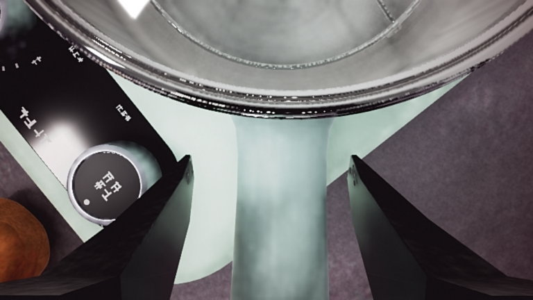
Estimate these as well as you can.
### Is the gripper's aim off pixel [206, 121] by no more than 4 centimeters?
Yes.

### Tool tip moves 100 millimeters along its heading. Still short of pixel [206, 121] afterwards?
No.

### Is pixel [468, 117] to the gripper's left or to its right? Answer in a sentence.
With the gripper as reference, pixel [468, 117] sits to the right.

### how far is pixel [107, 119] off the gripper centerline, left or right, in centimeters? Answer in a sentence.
In the left-right direction, pixel [107, 119] is displaced from the claw by 7.0 centimeters to the left.

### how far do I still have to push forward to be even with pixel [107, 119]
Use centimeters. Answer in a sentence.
The forward distance from the fingertips along the tool axis to pixel [107, 119] is 4.5 centimeters.

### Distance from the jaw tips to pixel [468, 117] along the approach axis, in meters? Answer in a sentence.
The remaining forward travel before the fingers are even with pixel [468, 117] is 0.092 meters.

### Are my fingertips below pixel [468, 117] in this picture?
Yes.

